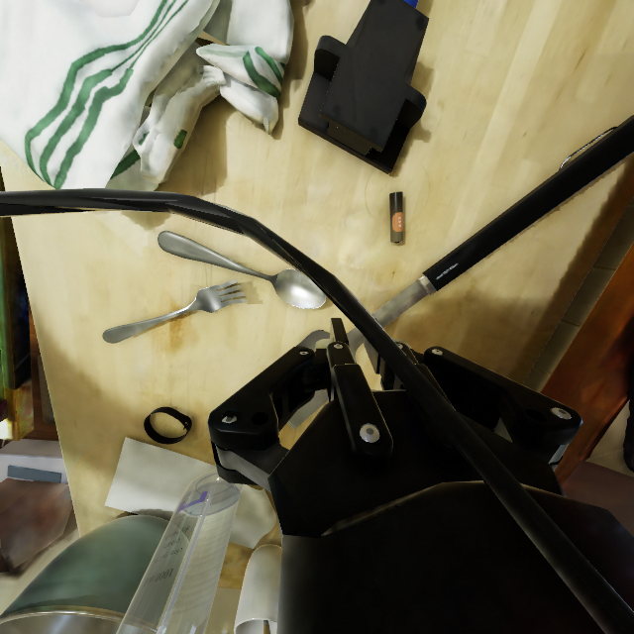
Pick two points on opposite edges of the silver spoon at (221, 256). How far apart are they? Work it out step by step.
True size ≈ 19.3 cm
Endpoints: (162, 231), (325, 300)
Size in pixels = √((325 - 162)² + (300 - 231)²) = 177 px
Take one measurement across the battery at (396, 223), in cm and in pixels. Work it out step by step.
True size ≈ 4.9 cm
Endpoints: (396, 192), (396, 242)
Size in pixels = 242 - 192 = 50 px
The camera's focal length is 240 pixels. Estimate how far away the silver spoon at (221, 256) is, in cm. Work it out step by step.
Distance = focal length × true size / size in pixels = 240 × 19.3 / 177 = 26.2 cm
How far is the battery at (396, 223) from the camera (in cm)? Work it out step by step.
Distance = focal length × true size / size in pixels = 240 × 4.9 / 50 = 23.5 cm
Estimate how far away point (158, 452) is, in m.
0.37
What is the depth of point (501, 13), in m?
0.21
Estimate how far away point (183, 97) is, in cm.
19.6
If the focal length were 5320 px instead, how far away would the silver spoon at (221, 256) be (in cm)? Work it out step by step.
Distance = focal length × true size / size in pixels = 5320 × 19.3 / 177 = 580.1 cm
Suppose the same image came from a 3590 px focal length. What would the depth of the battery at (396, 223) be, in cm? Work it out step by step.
Distance = focal length × true size / size in pixels = 3590 × 4.9 / 50 = 351.8 cm
